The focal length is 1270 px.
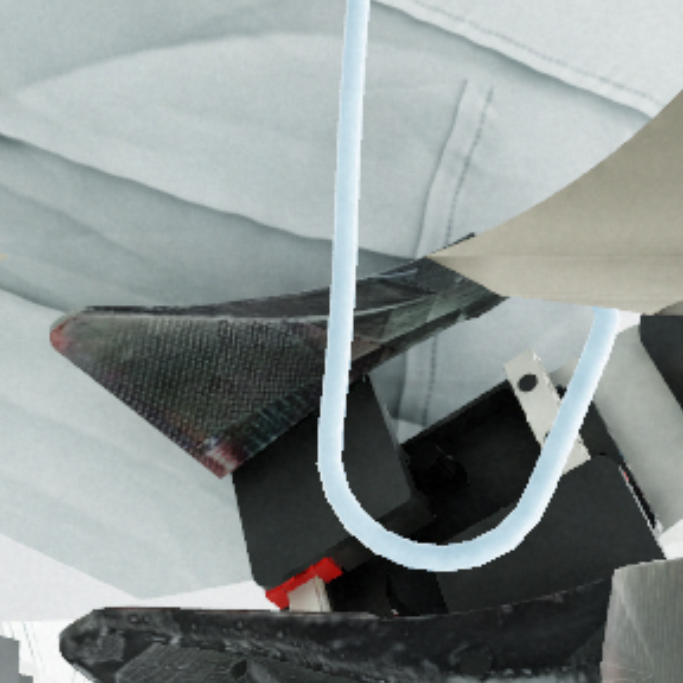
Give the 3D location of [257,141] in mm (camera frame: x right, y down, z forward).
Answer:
(-25, -60, 377)

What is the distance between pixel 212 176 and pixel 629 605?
27.0cm

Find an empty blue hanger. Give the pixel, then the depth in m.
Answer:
[340, 340], 0.237 m

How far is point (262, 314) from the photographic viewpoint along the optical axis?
1.098 ft

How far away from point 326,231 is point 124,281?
6.3 cm

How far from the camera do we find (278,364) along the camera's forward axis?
13.60 inches

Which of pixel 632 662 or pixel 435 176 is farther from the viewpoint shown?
pixel 435 176

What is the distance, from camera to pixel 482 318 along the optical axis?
392mm

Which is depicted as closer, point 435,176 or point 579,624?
point 579,624

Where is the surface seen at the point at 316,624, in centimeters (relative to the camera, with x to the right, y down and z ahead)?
(-0.5, 5.6, 26.1)

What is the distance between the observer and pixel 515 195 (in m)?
0.382

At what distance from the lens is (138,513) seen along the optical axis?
41.6 centimetres

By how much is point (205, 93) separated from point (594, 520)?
16.8cm

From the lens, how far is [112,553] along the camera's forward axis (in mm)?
422

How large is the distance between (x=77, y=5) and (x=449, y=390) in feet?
0.535

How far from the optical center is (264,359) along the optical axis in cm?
34.3

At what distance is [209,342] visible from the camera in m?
0.334
